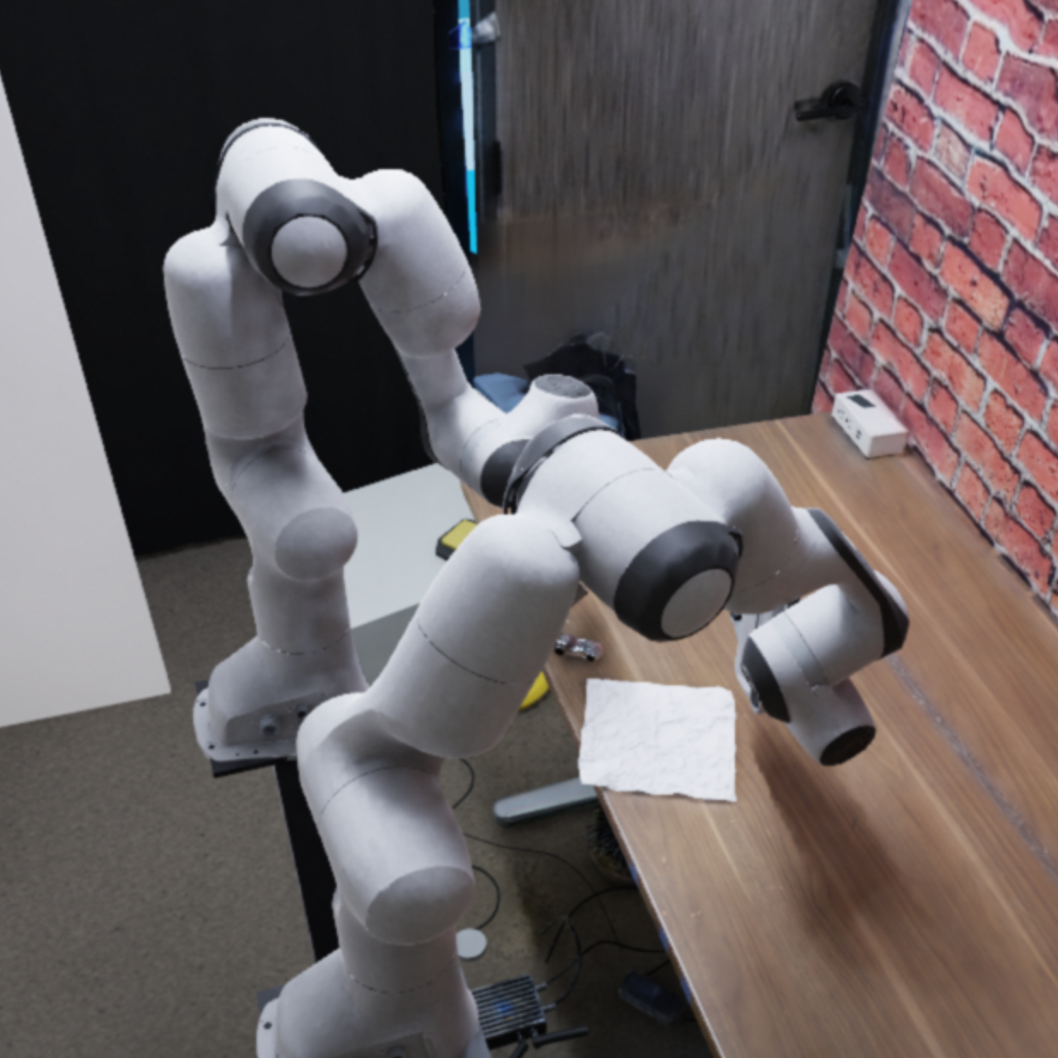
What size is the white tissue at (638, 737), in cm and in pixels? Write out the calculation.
Physical size ≈ 19.7 cm
Endpoints: (581, 734), (734, 744)
Size in pixels = √((734 - 581)² + (744 - 734)²) = 153 px
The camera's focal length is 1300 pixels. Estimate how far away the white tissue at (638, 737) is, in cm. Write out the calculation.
Distance from the camera = focal length · physical size / size in pixels = 1300 · 19.7 / 153 = 167.4 cm
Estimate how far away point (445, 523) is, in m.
2.926
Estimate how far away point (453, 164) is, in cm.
286.6
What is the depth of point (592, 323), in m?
3.313
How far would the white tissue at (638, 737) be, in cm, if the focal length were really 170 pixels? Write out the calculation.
Distance from the camera = focal length · physical size / size in pixels = 170 · 19.7 / 153 = 21.9 cm
